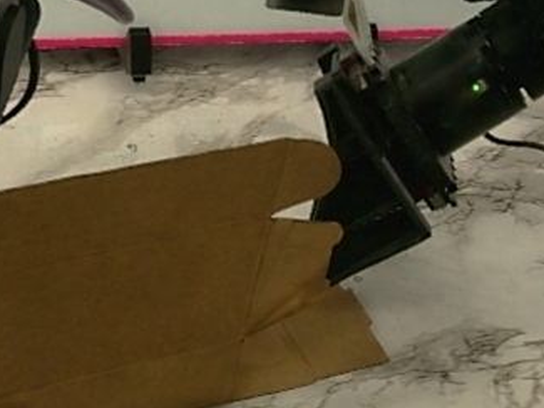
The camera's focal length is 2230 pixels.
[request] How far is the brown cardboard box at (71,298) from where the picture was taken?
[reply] around 1.094 meters
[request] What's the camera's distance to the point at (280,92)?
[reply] around 1.435 meters
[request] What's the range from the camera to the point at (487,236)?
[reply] around 1.363 meters
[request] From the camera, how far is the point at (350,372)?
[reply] around 1.252 meters
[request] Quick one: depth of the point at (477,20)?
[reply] around 1.197 meters
